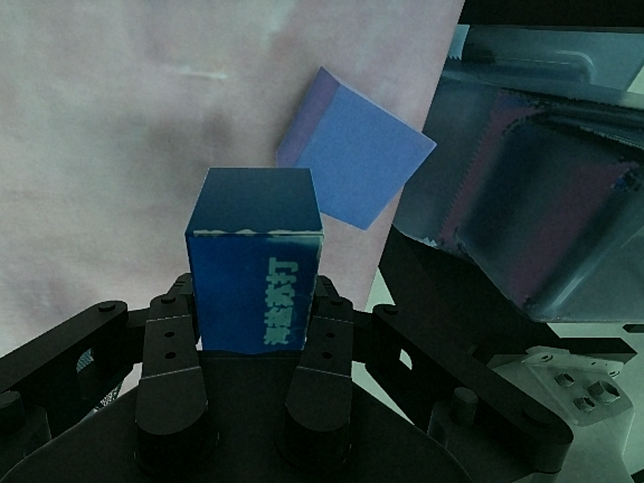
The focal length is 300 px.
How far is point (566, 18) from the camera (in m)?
0.299
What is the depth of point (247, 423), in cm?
6.2
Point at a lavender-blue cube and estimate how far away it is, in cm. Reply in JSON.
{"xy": [366, 153], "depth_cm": 17.8}
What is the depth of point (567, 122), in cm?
33.5
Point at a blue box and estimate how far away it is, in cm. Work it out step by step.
Location: (255, 290)
Edges: (189, 261), (319, 261)
Size in pixels = 319 - 189 = 130 px
Actual size ≈ 4.4 cm
Depth = focal length * actual size / size in pixels = 300 * 4.4 / 130 = 10.2 cm
